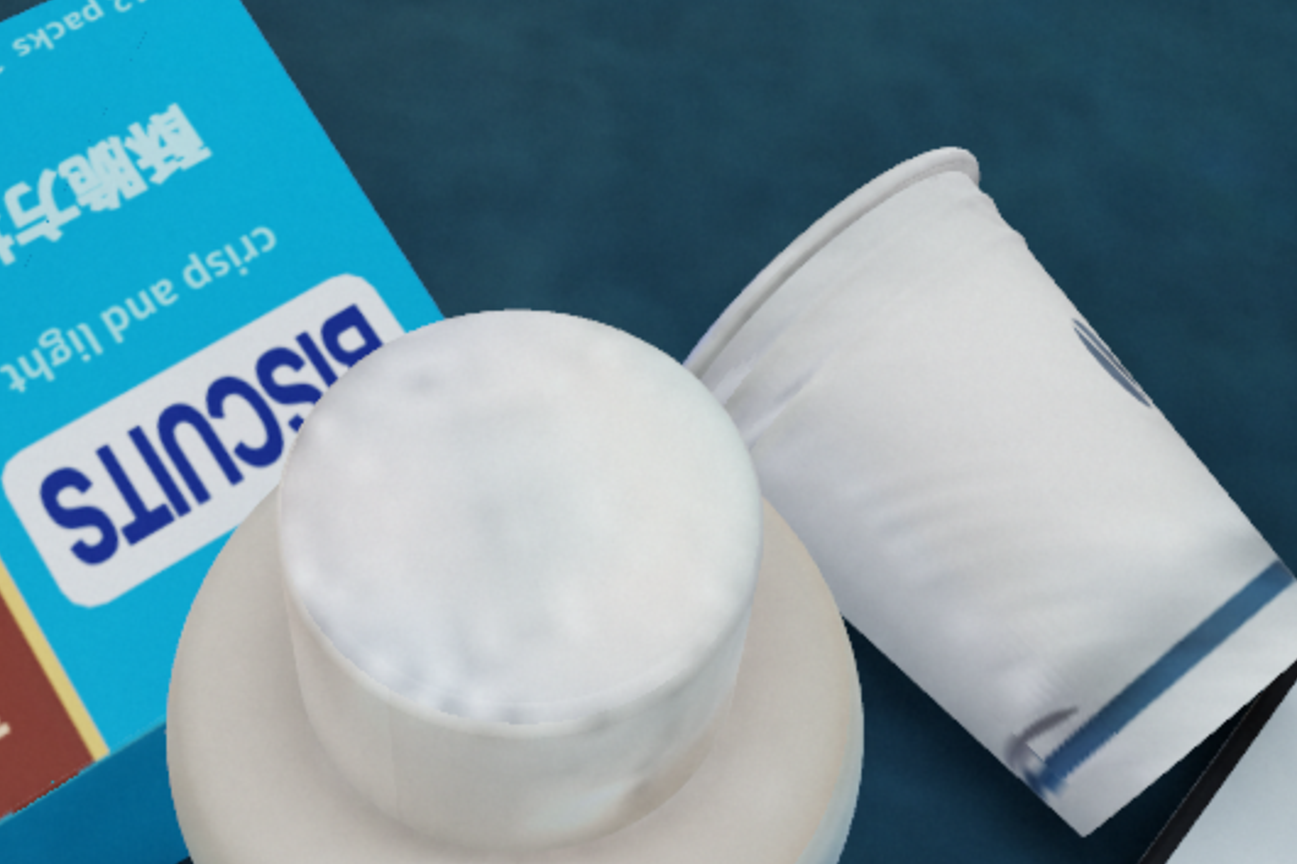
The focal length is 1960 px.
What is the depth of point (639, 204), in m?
0.388
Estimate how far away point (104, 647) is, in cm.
28.7
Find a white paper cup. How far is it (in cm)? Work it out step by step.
Pixel: (980, 407)
Edges: (795, 240), (1189, 751)
Apparent size = sqrt((1189 - 795)^2 + (751 - 240)^2) = 645 px
True size: about 9.7 cm
Distance from the camera = focal length * true size / apparent size = 1960 * 9.7 / 645 = 29.5 cm
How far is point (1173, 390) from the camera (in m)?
0.373
